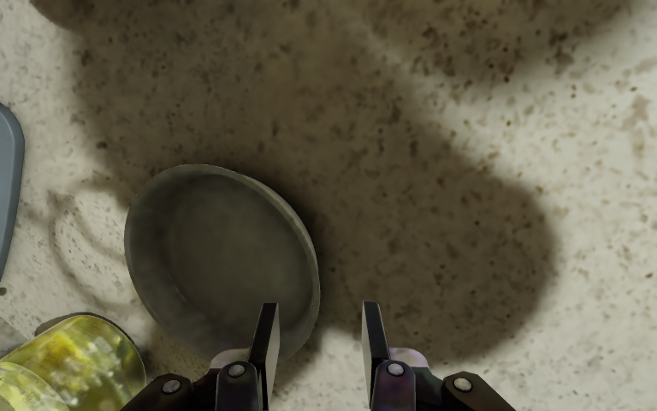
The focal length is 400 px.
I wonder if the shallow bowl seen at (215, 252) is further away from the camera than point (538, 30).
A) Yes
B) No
A
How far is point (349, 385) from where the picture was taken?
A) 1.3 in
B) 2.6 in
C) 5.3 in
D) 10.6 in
D
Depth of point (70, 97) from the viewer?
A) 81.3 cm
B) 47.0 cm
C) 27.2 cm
C
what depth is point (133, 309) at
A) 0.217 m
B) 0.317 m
B
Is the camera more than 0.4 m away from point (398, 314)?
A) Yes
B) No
B
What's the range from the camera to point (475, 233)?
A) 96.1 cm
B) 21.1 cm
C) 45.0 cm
B
